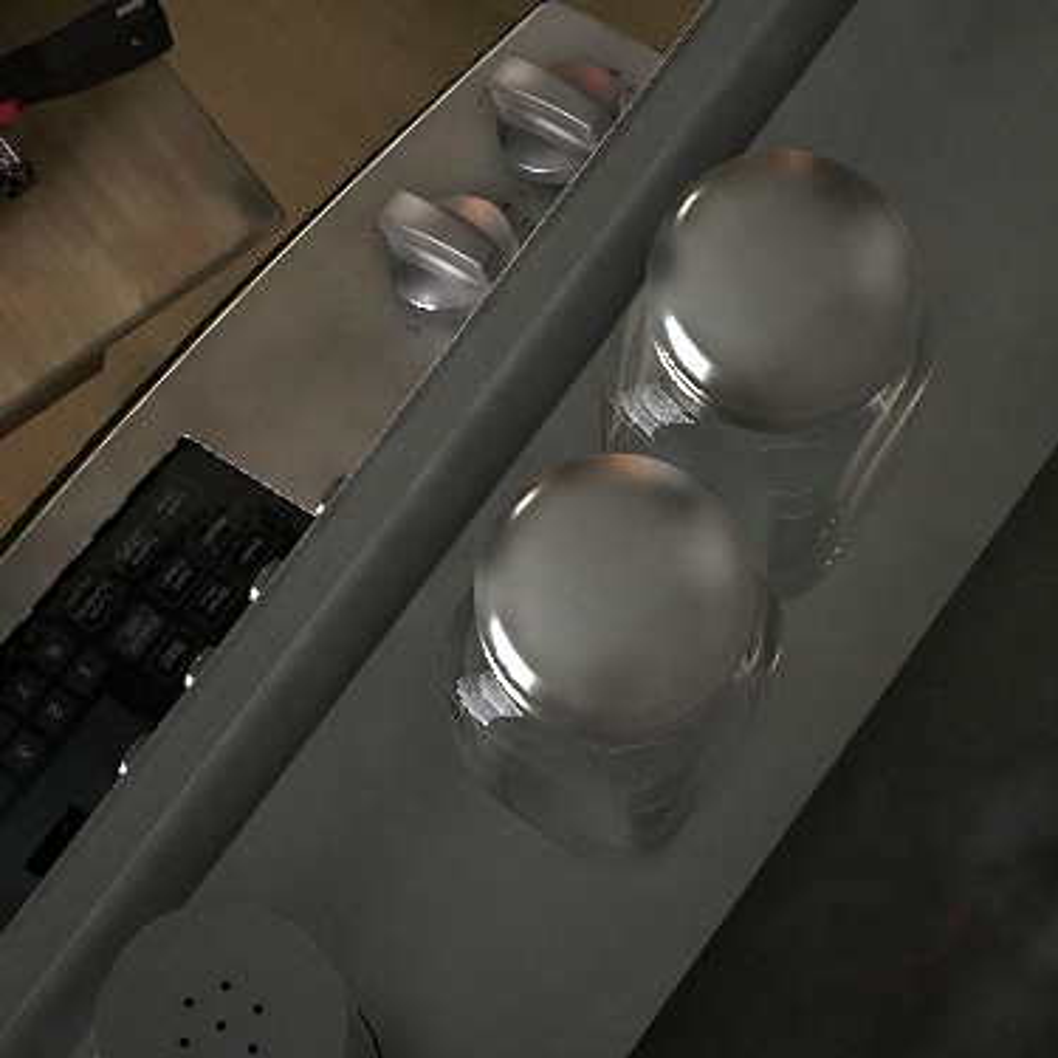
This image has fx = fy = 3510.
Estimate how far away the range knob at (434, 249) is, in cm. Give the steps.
Physical size ~ 4.9 cm
Edges: (400, 296), (474, 197)
Size in pixels = sqrt((474 - 400)**2 + (296 - 197)**2) = 124 px
Depth = focal length * physical size / size in pixels = 3510 * 4.9 / 124 = 138.7 cm
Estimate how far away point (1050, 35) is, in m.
0.562
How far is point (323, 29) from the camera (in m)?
2.367
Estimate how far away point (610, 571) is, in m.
0.436
